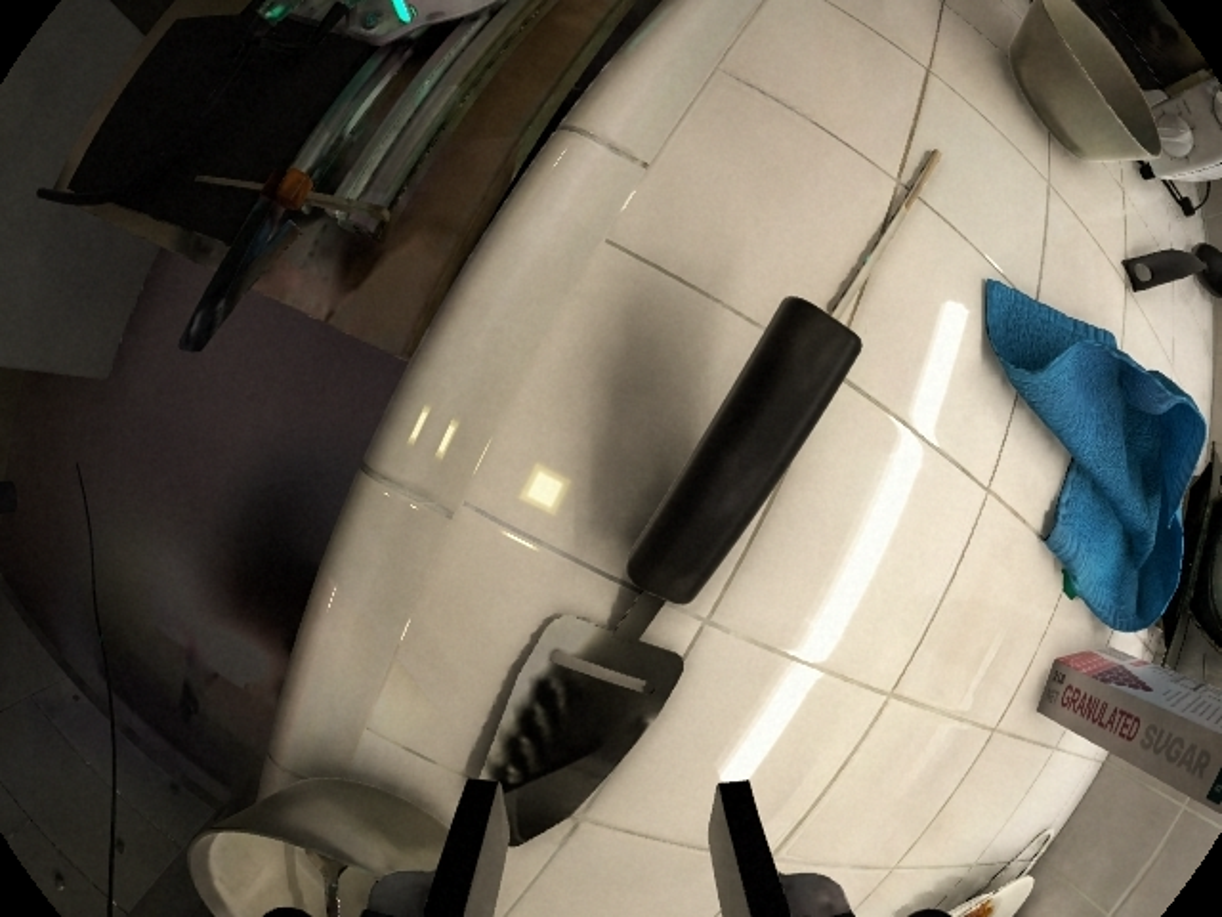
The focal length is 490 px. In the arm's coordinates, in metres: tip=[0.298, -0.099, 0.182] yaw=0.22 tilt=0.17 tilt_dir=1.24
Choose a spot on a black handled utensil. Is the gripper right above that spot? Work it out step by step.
Black handled utensil: at (795, 367)
Where the gripper would land: (589, 659)
Offset right in the image: about 0.054 m
Offset up in the image: about 0.102 m
Image right, in the arm's axes = (cos(yaw), sin(yaw)) = (cos(0.22), sin(0.22)) = (0.976, 0.218)
Image up, in the arm's axes = (-sin(yaw), cos(yaw)) = (-0.218, 0.976)
Move = offset right * image right + offset up * image up = 0.054 * (0.976, 0.218) + 0.102 * (-0.218, 0.976) = (0.030, 0.111) m
New position = tip + move = (0.298, -0.099) + (0.030, 0.111) = (0.328, 0.012) m
Length of the move = sqrt(0.030^2 + 0.111^2) = 0.115 m
Lined up (within 0.02 m)? 0.115 >= 0.02, so no
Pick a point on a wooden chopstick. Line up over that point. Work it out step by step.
Wooden chopstick: at (894, 226)
Where the gripper would land: (589, 659)
Offset right in the image: about 0.136 m
Offset up in the image: about 0.180 m
Image right, in the arm's axes = (cos(yaw), sin(yaw)) = (cos(0.22), sin(0.22)) = (0.976, 0.218)
Image up, in the arm's axes = (-sin(yaw), cos(yaw)) = (-0.218, 0.976)
Move = offset right * image right + offset up * image up = 0.136 * (0.976, 0.218) + 0.180 * (-0.218, 0.976) = (0.093, 0.205) m
New position = tip + move = (0.298, -0.099) + (0.093, 0.205) = (0.391, 0.106) m
Length of the move = sqrt(0.093^2 + 0.205^2) = 0.225 m
Lined up to begin with (within 0.02 m)? 0.225 >= 0.02, so no
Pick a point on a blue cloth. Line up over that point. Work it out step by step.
Blue cloth: at (1127, 497)
Where the gripper would land: (589, 659)
Offset right in the image: about 0.318 m
Offset up in the image: about 0.052 m
Image right, in the arm's axes = (cos(yaw), sin(yaw)) = (cos(0.22), sin(0.22)) = (0.976, 0.218)
Image up, in the arm's axes = (-sin(yaw), cos(yaw)) = (-0.218, 0.976)
Move = offset right * image right + offset up * image up = 0.318 * (0.976, 0.218) + 0.052 * (-0.218, 0.976) = (0.299, 0.120) m
New position = tip + move = (0.298, -0.099) + (0.299, 0.120) = (0.597, 0.021) m
Length of the move = sqrt(0.299^2 + 0.120^2) = 0.322 m
Lined up to begin with (within 0.02 m)? 0.322 >= 0.02, so no
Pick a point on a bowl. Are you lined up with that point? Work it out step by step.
Bowl: at (1054, 125)
Where the gripper would land: (589, 659)
Offset right in the image: about 0.314 m
Offset up in the image: about 0.305 m
Image right, in the arm's axes = (cos(yaw), sin(yaw)) = (cos(0.22), sin(0.22)) = (0.976, 0.218)
Image up, in the arm's axes = (-sin(yaw), cos(yaw)) = (-0.218, 0.976)
Move = offset right * image right + offset up * image up = 0.314 * (0.976, 0.218) + 0.305 * (-0.218, 0.976) = (0.240, 0.366) m
New position = tip + move = (0.298, -0.099) + (0.240, 0.366) = (0.538, 0.267) m
Length of the move = sqrt(0.240^2 + 0.366^2) = 0.438 m
Lined up (within 0.02 m)? 0.438 >= 0.02, so no
